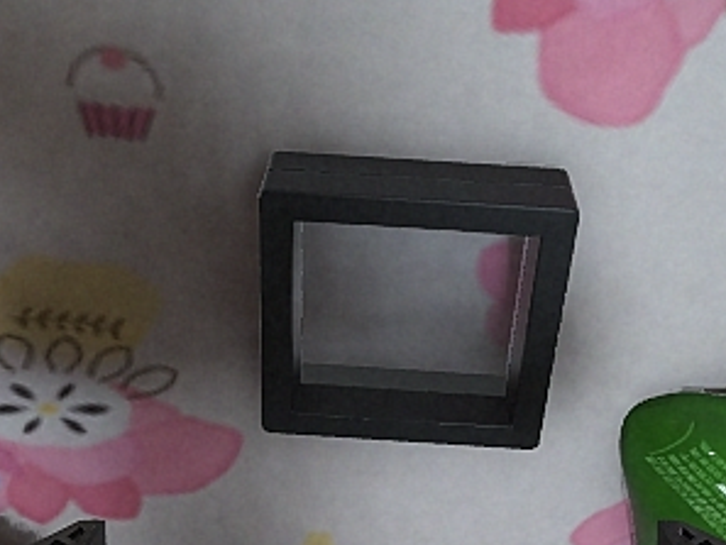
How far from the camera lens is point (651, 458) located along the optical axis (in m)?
0.259

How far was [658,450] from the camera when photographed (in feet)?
0.842

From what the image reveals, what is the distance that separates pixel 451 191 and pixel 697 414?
101 millimetres

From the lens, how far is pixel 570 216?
0.667 ft

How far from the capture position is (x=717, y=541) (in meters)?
0.157

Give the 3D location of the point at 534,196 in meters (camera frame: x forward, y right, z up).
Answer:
(0.206, 0.037, 0.017)

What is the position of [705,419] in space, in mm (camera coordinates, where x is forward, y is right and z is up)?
(254, 90, -38)

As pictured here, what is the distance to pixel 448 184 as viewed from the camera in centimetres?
20.9

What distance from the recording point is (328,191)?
0.670 ft

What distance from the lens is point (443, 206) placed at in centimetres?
20.4

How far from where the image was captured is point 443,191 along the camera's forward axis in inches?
8.13

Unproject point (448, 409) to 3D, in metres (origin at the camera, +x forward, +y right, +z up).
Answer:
(0.240, 0.021, -0.034)

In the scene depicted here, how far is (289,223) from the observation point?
208 mm
